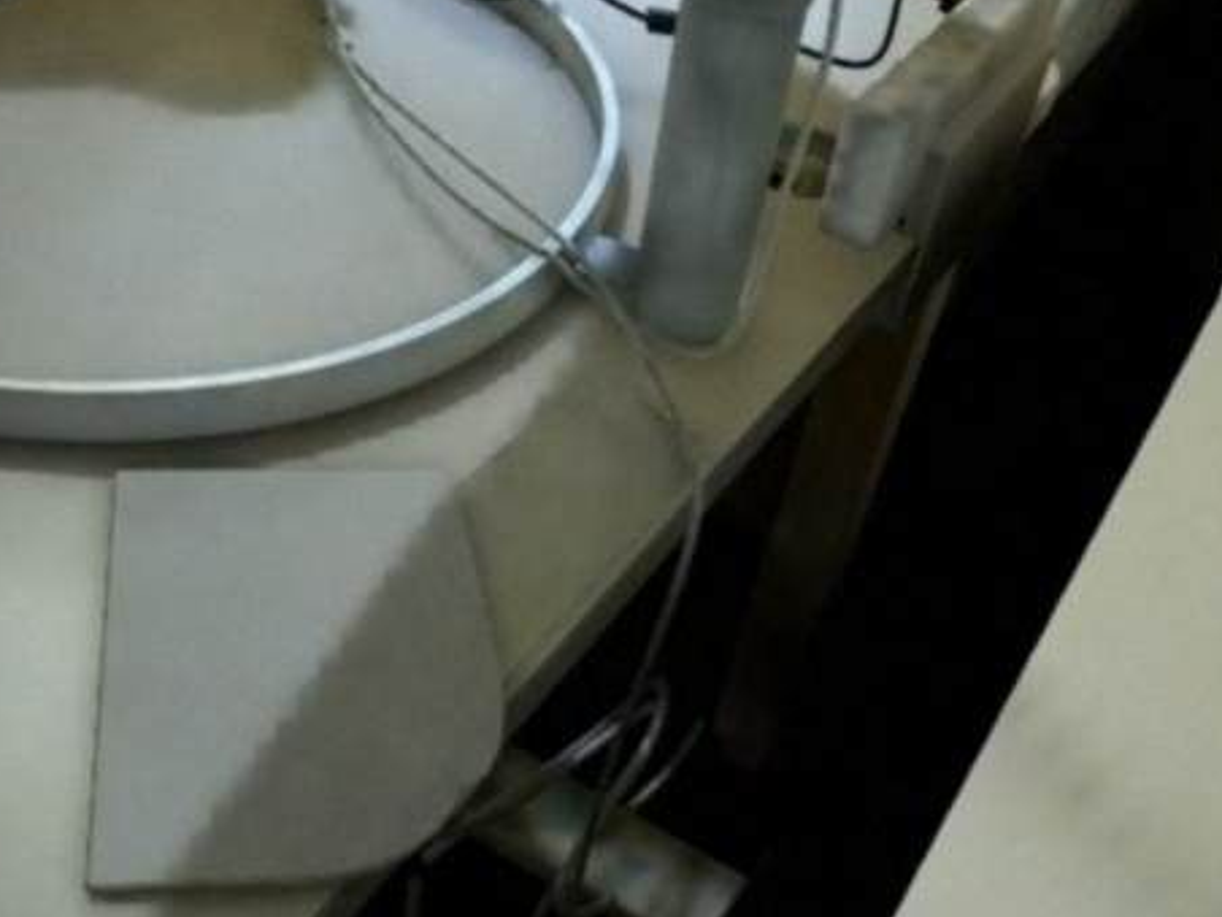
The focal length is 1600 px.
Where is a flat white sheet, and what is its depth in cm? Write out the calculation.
Pixel: (293, 664)
Edges: (100, 681), (500, 681)
Span in the image = 500 - 100 = 400 px
True span ~ 11.6 cm
Depth = focal length * true span / span in the image = 1600 * 11.6 / 400 = 46.4 cm
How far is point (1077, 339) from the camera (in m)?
2.134
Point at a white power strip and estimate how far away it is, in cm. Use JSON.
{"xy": [912, 123], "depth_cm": 67.1}
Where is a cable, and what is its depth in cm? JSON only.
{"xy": [533, 247], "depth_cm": 62.8}
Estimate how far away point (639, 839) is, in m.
1.389
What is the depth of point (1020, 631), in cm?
171.6
